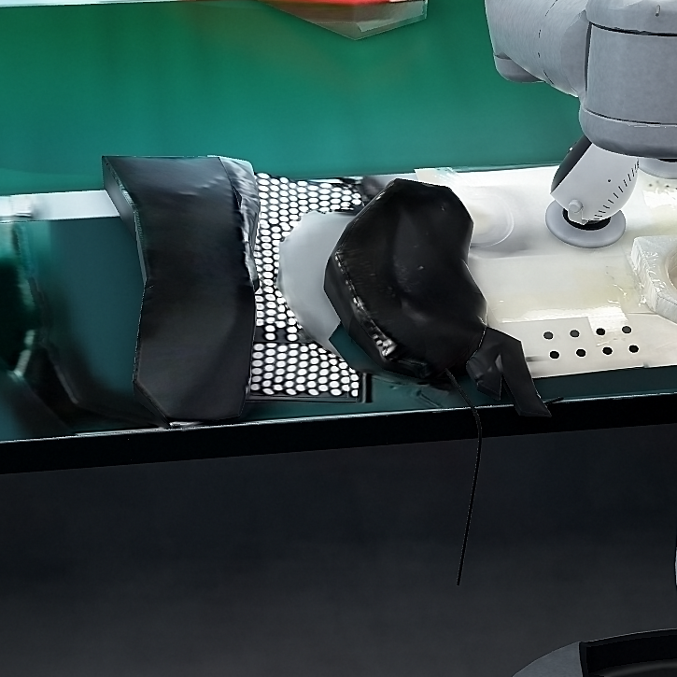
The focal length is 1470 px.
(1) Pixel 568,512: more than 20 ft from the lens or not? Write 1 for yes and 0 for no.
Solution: 0
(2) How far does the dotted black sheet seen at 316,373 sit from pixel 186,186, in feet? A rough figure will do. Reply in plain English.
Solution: My estimate is 1 ft.
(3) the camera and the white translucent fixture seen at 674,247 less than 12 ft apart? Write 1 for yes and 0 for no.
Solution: 1
